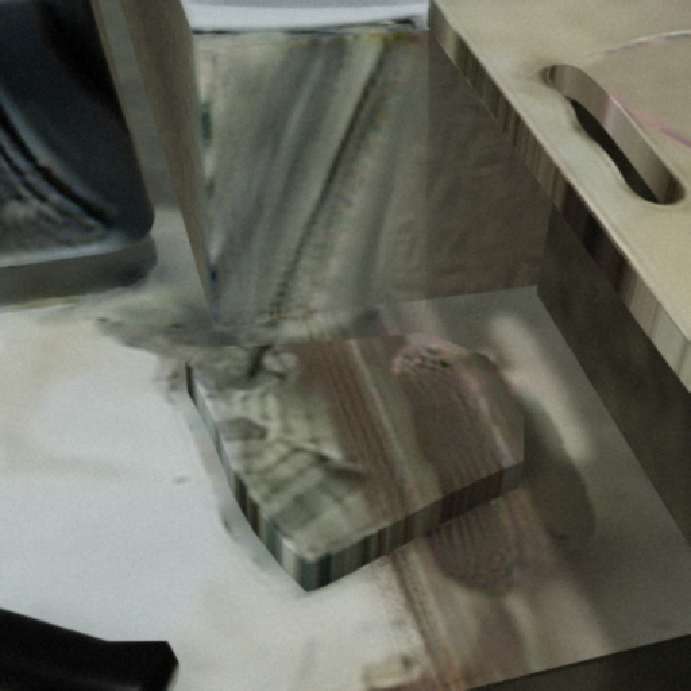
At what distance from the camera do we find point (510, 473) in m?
0.382

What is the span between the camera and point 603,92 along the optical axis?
338 mm

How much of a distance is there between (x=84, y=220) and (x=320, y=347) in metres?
0.103

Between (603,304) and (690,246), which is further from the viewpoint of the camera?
(603,304)

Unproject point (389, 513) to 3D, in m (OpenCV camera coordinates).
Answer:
(0.014, 0.053, 0.362)

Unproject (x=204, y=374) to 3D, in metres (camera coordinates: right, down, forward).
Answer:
(-0.050, 0.010, 0.408)

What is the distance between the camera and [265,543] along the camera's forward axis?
36.7 cm

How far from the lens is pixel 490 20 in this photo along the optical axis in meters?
0.370

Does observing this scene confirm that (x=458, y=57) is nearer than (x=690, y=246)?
No

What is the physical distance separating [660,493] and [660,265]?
0.135 meters

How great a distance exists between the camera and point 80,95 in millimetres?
422

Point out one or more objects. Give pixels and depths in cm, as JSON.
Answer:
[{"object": "brown-grey slab", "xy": [433, 409], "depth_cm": 39.8}]

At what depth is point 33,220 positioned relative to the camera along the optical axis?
0.431m

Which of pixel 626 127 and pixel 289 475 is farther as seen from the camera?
pixel 289 475

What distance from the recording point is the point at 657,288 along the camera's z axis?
266mm

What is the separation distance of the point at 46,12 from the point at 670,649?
30.2 cm

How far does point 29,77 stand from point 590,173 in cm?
21.8

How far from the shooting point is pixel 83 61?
0.420m
